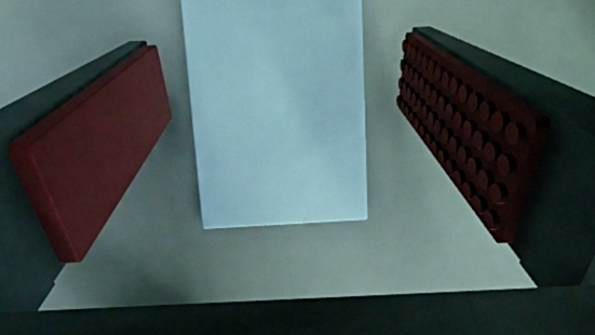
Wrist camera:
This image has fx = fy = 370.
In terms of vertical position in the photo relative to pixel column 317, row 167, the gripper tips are further up.
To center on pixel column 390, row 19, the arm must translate right.
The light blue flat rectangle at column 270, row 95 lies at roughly 11.6 centimeters from the camera.
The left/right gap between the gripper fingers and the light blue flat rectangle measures 0.4 centimeters to the left.
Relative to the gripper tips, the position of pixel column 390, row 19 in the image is higher.
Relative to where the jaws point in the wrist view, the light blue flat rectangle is 1.0 centimeters down.
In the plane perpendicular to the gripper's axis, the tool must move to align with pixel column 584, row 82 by 9.9 centimeters to the right and 0.7 centimeters down.
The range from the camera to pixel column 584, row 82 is 12.0 centimeters.
